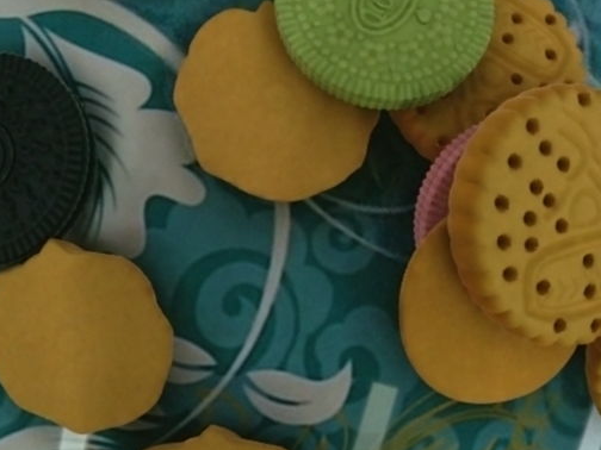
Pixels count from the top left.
the spot at (178, 216) depth: 13.3 cm
the green cookie near (396, 19) z distance from camera: 11.8 cm
depth at the spot at (307, 169): 12.4 cm
the black cookie near (14, 167) depth: 11.8 cm
